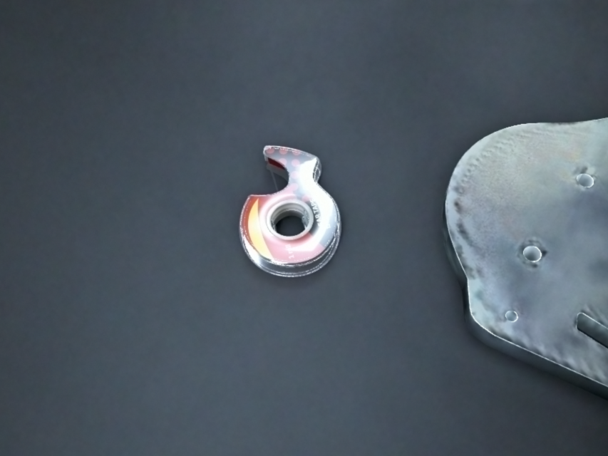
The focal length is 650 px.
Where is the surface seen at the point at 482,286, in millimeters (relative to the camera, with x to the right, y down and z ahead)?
(108, 35, 390)

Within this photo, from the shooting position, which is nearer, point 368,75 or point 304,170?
point 304,170

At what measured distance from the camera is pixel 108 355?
395 mm

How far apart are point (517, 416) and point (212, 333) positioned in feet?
0.61

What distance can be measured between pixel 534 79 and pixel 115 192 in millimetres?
319

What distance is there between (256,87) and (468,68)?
0.16m

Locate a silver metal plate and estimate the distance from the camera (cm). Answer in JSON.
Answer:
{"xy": [573, 199], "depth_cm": 41.7}

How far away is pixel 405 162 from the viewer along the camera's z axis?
17.96 inches

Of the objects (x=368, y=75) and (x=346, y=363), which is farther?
(x=368, y=75)

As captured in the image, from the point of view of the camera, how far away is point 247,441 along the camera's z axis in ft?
1.21

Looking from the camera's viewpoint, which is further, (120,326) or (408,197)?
(408,197)

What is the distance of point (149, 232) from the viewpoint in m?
0.43

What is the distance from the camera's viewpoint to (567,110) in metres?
0.47

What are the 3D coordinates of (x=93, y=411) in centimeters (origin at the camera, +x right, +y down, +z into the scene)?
(-12.2, 10.6, 37.9)

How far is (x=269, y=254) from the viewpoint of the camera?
40.4cm

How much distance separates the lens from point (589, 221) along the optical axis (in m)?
0.41

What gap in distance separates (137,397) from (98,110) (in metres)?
0.22

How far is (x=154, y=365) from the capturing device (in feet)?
1.28
